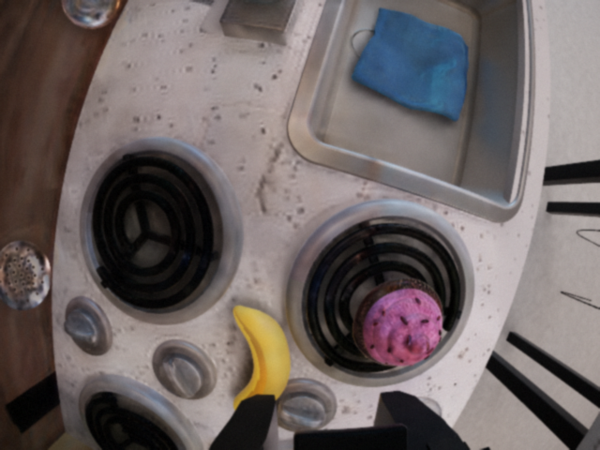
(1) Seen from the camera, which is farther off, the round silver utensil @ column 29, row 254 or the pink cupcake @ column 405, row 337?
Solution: The round silver utensil
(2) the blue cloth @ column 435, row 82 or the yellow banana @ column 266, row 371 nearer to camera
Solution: The yellow banana
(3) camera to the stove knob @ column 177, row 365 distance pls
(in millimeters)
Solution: 191 millimeters
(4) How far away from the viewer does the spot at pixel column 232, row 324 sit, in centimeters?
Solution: 20.0 centimeters
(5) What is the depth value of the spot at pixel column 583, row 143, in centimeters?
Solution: 75.4 centimeters
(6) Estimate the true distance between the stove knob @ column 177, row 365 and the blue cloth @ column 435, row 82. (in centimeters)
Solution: 32.2 centimeters
